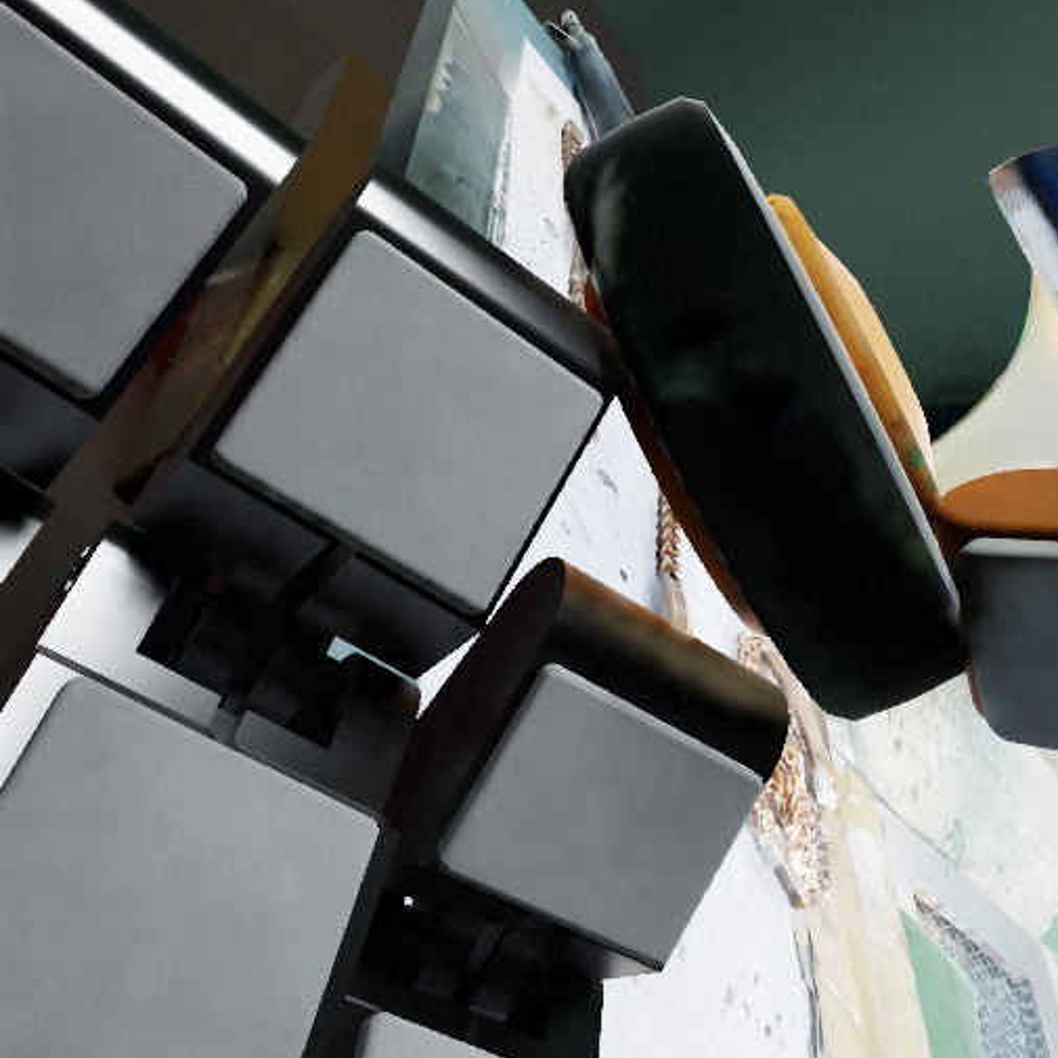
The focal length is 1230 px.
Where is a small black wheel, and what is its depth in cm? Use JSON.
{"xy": [761, 466], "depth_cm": 10.9}
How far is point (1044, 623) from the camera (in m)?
0.119
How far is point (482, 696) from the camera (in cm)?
11.8
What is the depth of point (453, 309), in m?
0.105
